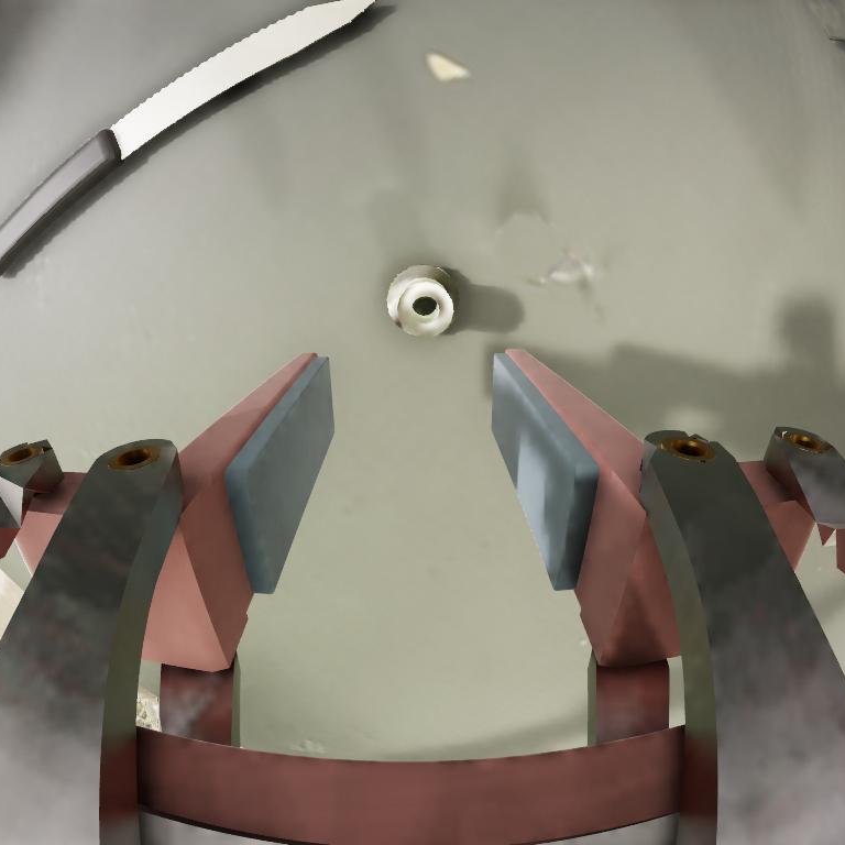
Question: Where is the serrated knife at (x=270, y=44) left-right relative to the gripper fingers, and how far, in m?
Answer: Left: 0.047 m

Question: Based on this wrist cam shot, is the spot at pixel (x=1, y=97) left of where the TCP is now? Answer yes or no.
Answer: Yes

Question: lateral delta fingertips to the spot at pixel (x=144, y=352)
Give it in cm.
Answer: Left: 10.5 cm

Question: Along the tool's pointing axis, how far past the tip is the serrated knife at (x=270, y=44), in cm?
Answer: 4.7 cm

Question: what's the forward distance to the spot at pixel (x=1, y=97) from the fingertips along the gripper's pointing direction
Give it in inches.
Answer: 2.1 in

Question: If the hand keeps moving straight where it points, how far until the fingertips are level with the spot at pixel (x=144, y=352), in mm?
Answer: 54 mm

